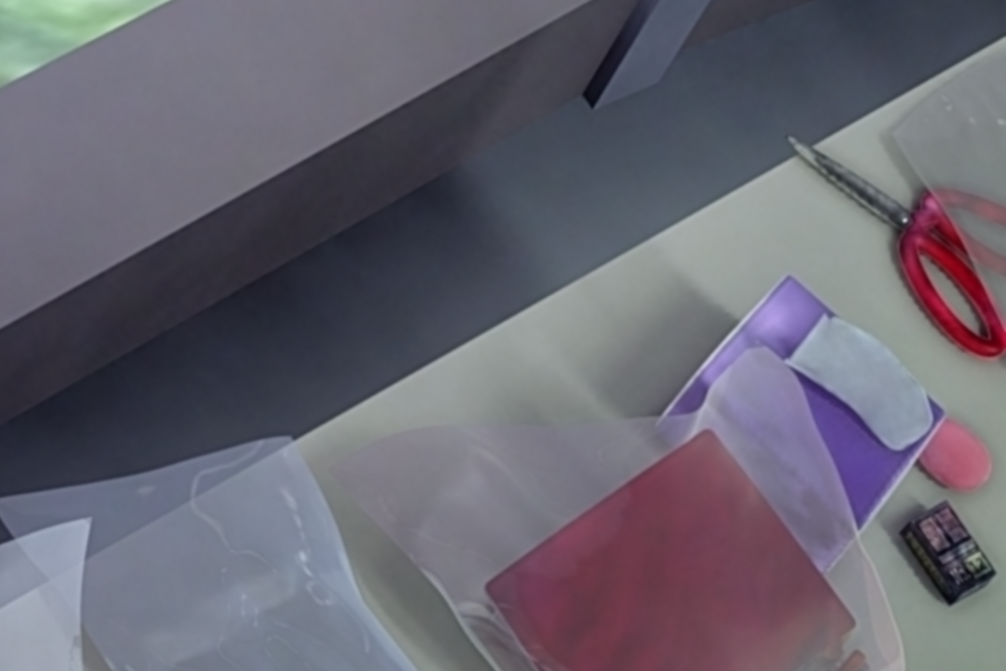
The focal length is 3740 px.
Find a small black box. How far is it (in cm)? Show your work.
Pixel: (965, 575)
Opposite edges: (920, 514), (974, 592)
Apparent size = √((974 − 920)² + (592 − 514)²) = 95 px
True size ≈ 5.1 cm
Distance = focal length × true size / apparent size = 3740 × 5.1 / 95 = 200.8 cm
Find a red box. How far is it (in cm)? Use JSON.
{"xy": [577, 595], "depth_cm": 188.4}
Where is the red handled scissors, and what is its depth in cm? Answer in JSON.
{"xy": [969, 279], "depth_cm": 213.7}
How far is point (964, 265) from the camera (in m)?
2.14
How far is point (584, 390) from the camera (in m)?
2.04
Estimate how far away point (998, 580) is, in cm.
204.9
